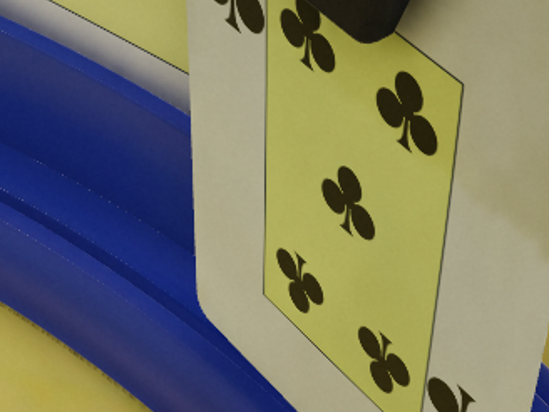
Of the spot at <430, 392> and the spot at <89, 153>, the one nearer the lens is the spot at <430, 392>.
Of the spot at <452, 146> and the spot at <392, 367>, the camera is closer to the spot at <452, 146>.
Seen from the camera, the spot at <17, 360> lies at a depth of 23.6 cm.
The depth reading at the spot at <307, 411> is 20.1 cm.
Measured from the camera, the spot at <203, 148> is 19.4 cm away.
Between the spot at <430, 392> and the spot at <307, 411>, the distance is 3.4 cm.
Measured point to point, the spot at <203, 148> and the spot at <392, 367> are 4.0 cm apart.
